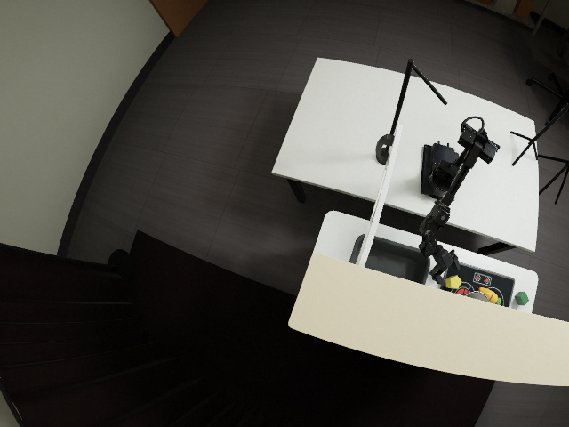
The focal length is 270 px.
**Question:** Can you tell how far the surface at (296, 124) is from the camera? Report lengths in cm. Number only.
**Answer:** 106.2

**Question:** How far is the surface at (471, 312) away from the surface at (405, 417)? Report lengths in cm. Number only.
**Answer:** 118.2

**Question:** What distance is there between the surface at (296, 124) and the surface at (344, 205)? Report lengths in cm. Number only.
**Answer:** 52.4

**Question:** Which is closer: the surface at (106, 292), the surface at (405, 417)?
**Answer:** surface at (405, 417)

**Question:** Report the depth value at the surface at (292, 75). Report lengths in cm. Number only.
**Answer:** 167.6

